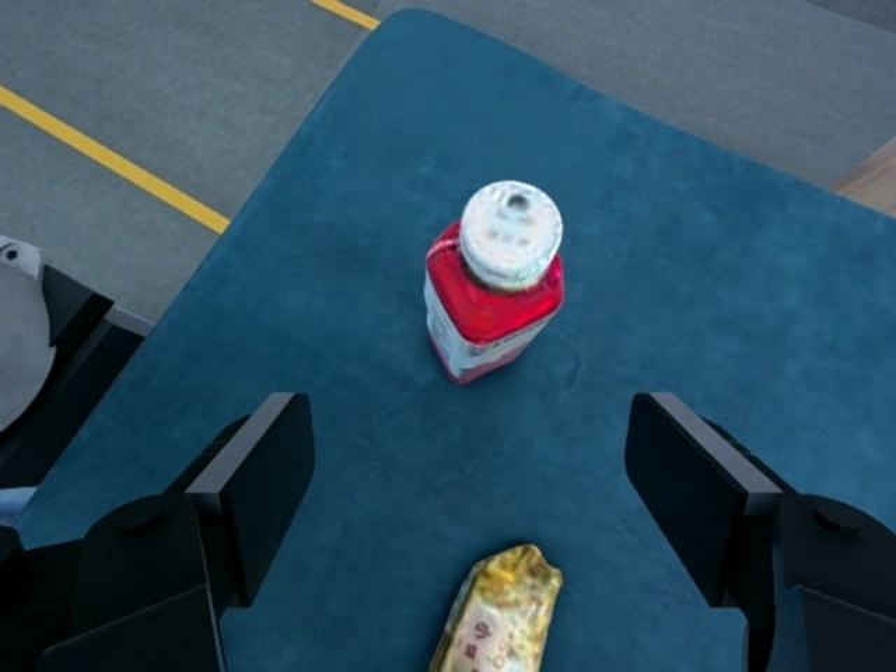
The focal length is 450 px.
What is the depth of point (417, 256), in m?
0.366
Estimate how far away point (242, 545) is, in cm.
6.9
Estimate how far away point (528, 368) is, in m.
0.345
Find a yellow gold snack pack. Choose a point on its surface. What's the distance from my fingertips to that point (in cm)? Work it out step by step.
Where the fingertips would meet: at (470, 425), depth ≈ 10.5 cm
Yellow gold snack pack: at (503, 619), depth ≈ 26.9 cm
Forward = object depth - fingertip depth = 26.9 - 10.5 = 16.4 cm
Right of the fingertips ≈ 2.8 cm
Down from the fingertips ≈ 15.0 cm
Distance = √(forward² + right² + down²) = √(16.4² + 2.8² + 15.0²) = 22.4 cm
